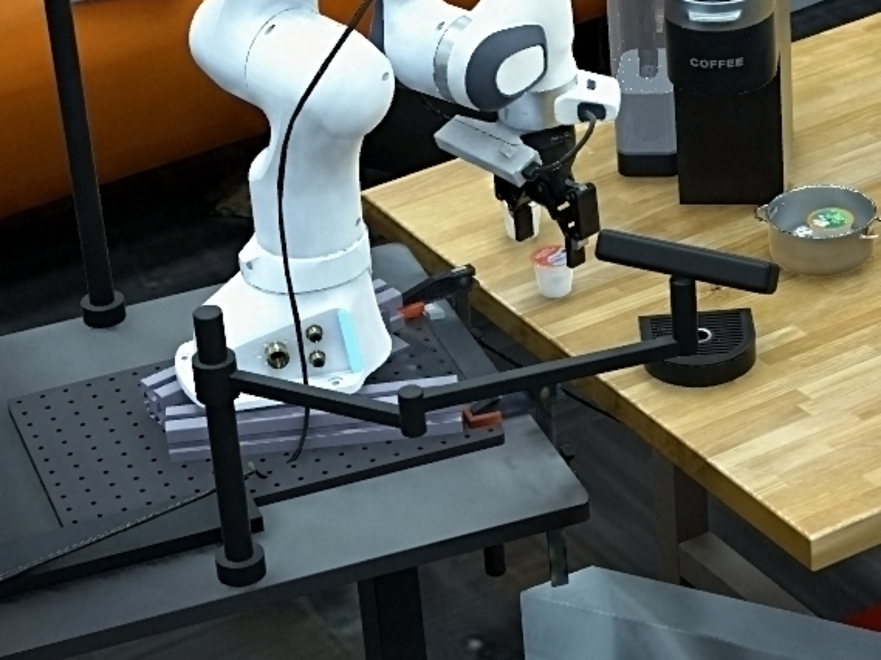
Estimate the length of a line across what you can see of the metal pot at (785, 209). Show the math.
Actual size: about 12.7 cm
Edges: (769, 252), (876, 207)
Size in pixels = sqrt((876 - 769)^2 + (252 - 207)^2) = 116 px
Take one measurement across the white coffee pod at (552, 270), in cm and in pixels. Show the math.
Actual size: about 5.9 cm
Edges: (545, 246), (561, 297)
Size in pixels = sqrt((561 - 545)^2 + (297 - 246)^2) = 53 px
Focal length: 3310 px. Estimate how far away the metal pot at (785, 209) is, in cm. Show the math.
Depth = focal length * actual size / size in pixels = 3310 * 12.7 / 116 = 362.4 cm
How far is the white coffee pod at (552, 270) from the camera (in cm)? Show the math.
Depth = focal length * actual size / size in pixels = 3310 * 5.9 / 53 = 368.5 cm
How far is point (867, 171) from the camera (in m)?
3.84
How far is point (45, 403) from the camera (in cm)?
350.5
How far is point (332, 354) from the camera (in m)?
3.37
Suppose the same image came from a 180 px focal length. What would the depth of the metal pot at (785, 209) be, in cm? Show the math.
Depth = focal length * actual size / size in pixels = 180 * 12.7 / 116 = 19.7 cm
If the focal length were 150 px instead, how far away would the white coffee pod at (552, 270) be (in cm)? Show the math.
Depth = focal length * actual size / size in pixels = 150 * 5.9 / 53 = 16.7 cm
